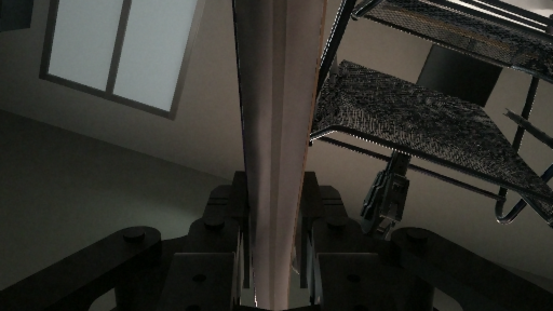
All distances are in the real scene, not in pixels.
how far away is the spot at pixel 331,246 from the spot at pixel 206,243
Answer in a sentence. In the real scene, the spot at pixel 206,243 and the spot at pixel 331,246 are separated by 28 millimeters, point to point.
Which sits in front relative to the camera, the black mesh file tray at 462,112 or the spot at pixel 455,167? Answer in a sentence. Comparing how far the black mesh file tray at 462,112 and the spot at pixel 455,167 are from the camera, the nearer is the spot at pixel 455,167.
Looking at this photo, what's the depth of the spot at pixel 331,246? Answer in a sentence. The z-distance from the camera to the spot at pixel 331,246 is 107 millimeters.
Which object has the greater depth, the spot at pixel 539,180 or the spot at pixel 206,243? Answer in a sentence. For the spot at pixel 539,180 versus the spot at pixel 206,243, the deeper object is the spot at pixel 539,180.
Distance from the black mesh file tray at 462,112 to the spot at pixel 381,156? Answer in a sentence. A string stretched from the spot at pixel 381,156 to the black mesh file tray at 462,112 would measure 136 millimeters.
